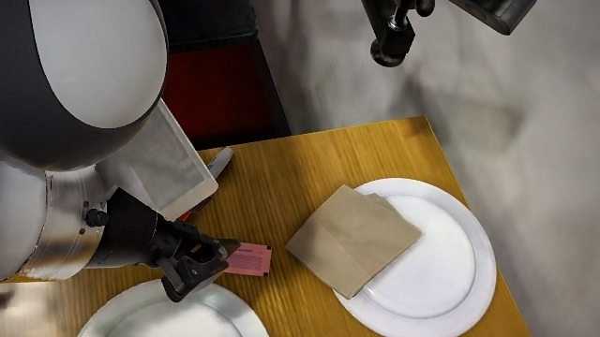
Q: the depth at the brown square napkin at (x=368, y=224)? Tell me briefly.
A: Roughly 24.5 inches from the viewpoint.
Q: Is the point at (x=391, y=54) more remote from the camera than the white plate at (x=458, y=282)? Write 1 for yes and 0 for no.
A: 0
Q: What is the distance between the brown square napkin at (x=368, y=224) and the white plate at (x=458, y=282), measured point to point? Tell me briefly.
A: Around 4.3 inches.
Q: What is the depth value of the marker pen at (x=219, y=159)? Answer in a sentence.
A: It's 25.2 inches away.
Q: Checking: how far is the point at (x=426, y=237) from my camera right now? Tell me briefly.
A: 24.6 inches.
